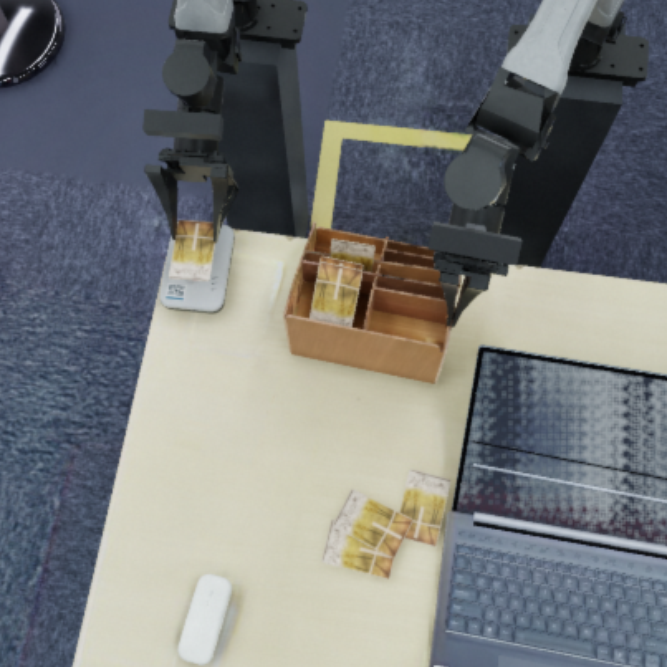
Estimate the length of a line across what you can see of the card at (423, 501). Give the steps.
Physical size ≈ 8.4 cm
Edges: (414, 541), (430, 475)
Size in pixels = √((430 − 414)² + (541 − 475)²) = 68 px
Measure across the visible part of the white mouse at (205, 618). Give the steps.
Physical size ≈ 10.0 cm
Edges: (192, 661), (218, 576)
Size in pixels = √((218 − 192)² + (661 − 576)²) = 89 px
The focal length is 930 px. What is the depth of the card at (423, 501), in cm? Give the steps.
Distance = focal length × physical size ÷ size in pixels = 930 × 8.4 ÷ 68 = 114.9 cm
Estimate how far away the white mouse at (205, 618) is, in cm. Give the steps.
Distance = focal length × physical size ÷ size in pixels = 930 × 10.0 ÷ 89 = 104.5 cm
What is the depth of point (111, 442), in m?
1.962
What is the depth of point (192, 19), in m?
1.131
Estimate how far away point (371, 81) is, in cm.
225.8
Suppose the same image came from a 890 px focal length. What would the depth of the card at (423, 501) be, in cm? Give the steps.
Distance = focal length × physical size ÷ size in pixels = 890 × 8.4 ÷ 68 = 109.9 cm
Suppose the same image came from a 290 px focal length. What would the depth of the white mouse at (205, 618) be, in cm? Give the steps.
Distance = focal length × physical size ÷ size in pixels = 290 × 10.0 ÷ 89 = 32.6 cm
